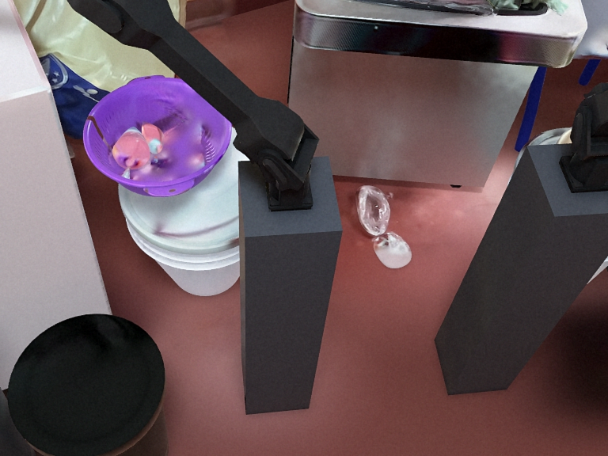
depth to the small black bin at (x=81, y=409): 1.197 m
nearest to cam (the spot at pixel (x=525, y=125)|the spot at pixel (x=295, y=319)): The spot at pixel (x=295, y=319)
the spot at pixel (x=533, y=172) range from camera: 1.127 m
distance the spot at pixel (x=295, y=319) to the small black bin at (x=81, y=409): 0.386 m
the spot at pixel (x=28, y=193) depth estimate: 1.111 m
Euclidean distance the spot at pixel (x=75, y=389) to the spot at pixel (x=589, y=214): 0.876 m
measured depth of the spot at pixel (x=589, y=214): 1.076 m
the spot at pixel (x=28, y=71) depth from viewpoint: 0.989 m
